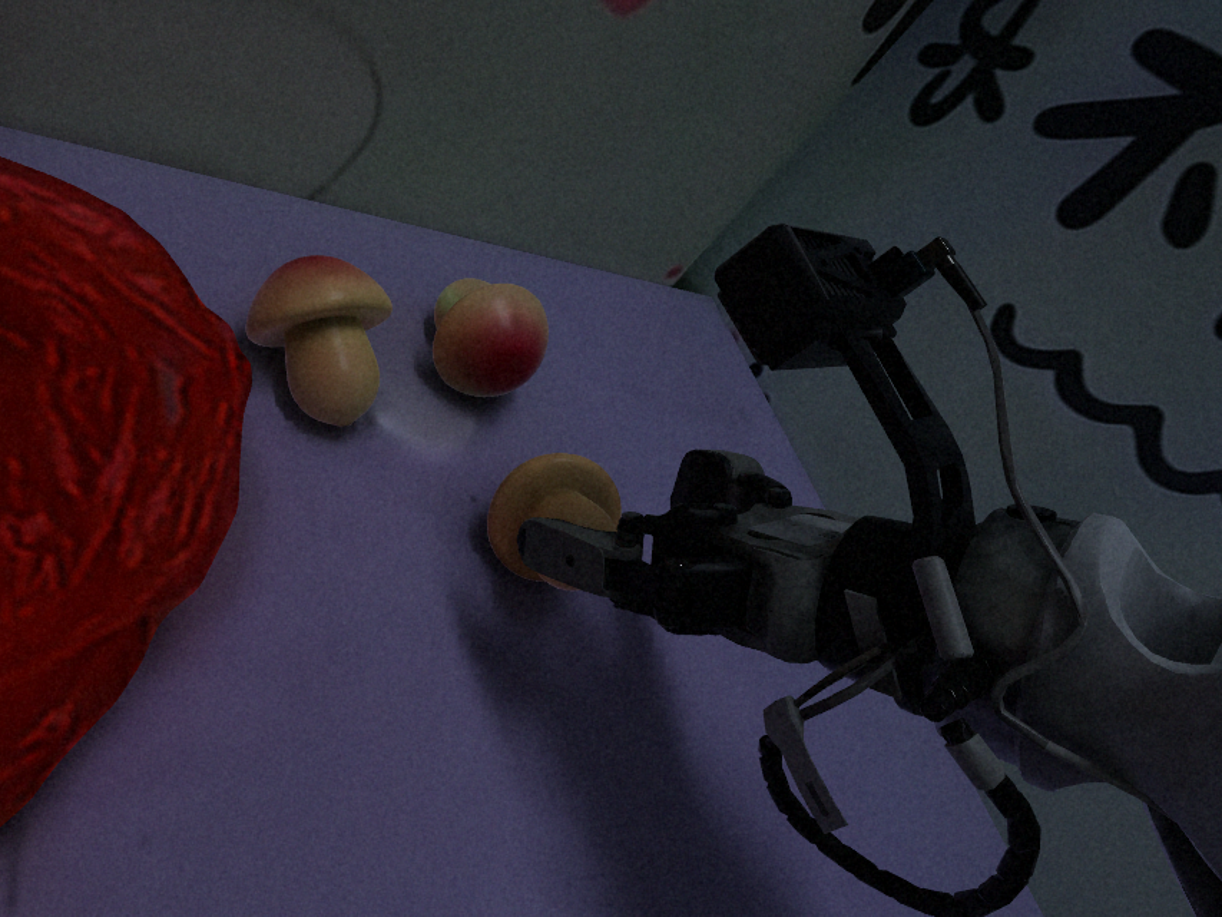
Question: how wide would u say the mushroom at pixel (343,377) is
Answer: 5.6 cm

